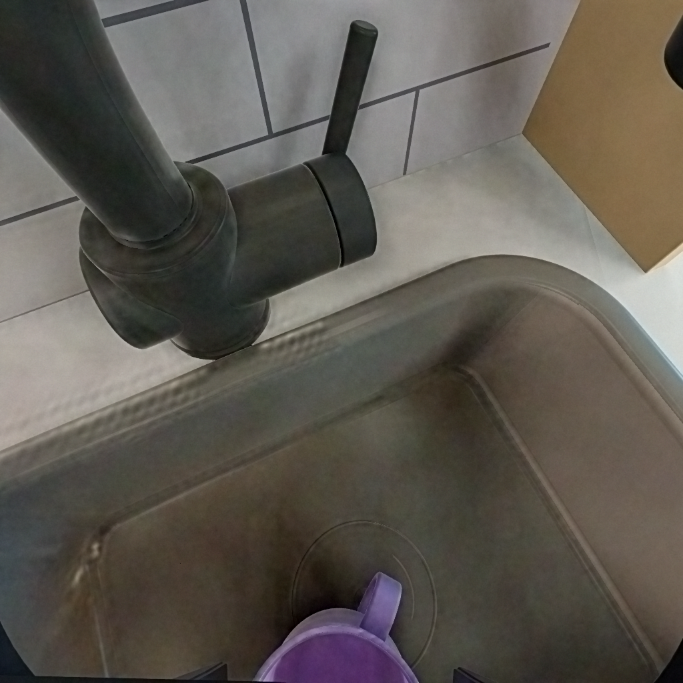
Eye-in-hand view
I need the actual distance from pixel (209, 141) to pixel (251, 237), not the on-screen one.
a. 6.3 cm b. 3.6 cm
b
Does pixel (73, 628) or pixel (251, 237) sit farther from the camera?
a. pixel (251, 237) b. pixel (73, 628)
b
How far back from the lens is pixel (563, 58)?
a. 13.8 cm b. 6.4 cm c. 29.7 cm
a
